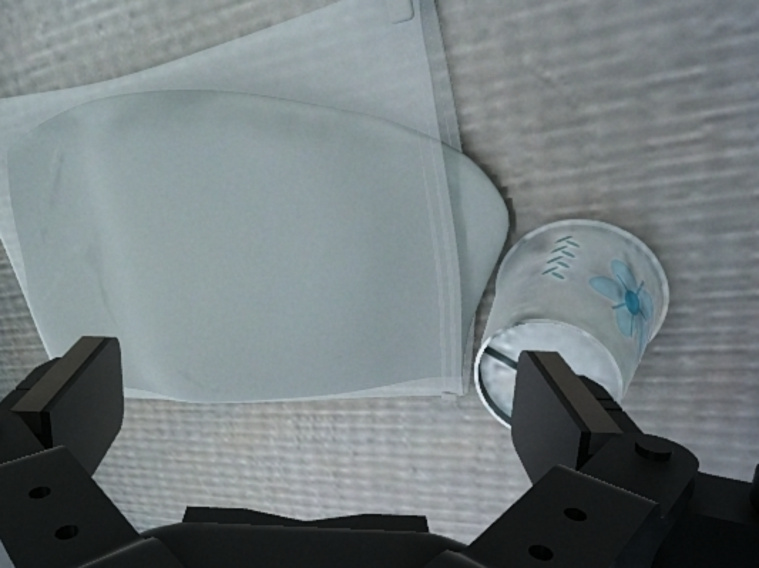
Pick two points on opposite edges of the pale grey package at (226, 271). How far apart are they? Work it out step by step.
Actual size ≈ 17.0 cm
Edge pixels: (187, 55), (250, 402)
Size in pixels = √((250 - 187)² + (402 - 55)²) = 353 px
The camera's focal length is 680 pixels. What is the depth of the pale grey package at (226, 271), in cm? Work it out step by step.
Distance = focal length × actual size / size in pixels = 680 × 17.0 / 353 = 32.7 cm
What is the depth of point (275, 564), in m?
0.077
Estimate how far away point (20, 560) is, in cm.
6.8
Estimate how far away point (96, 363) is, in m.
0.132
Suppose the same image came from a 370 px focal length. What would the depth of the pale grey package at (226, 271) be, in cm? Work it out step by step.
Distance = focal length × actual size / size in pixels = 370 × 17.0 / 353 = 17.8 cm
